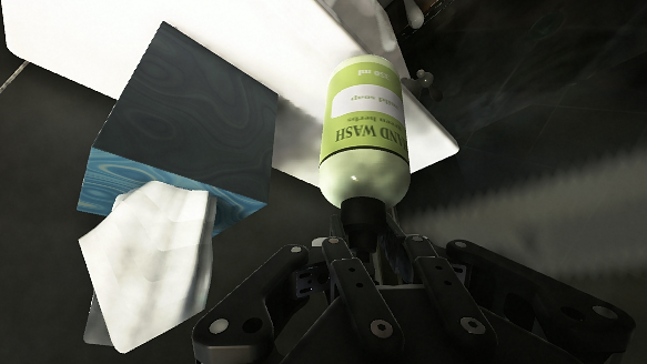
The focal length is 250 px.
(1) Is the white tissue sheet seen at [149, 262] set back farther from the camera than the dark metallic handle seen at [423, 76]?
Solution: no
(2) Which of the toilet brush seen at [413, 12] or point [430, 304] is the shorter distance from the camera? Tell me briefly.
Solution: Closer: point [430, 304]
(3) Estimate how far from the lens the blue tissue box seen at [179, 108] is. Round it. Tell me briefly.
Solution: Maybe 18 cm.
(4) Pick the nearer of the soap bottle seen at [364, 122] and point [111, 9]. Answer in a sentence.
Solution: The soap bottle seen at [364, 122] is in front.
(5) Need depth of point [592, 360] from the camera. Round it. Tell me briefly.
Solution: Close to 7 cm.
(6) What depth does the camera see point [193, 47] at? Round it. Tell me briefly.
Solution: About 21 cm from the camera.
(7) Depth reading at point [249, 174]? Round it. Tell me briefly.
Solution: Estimated at 20 cm.
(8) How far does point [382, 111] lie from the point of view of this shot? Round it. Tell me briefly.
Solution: About 16 cm.
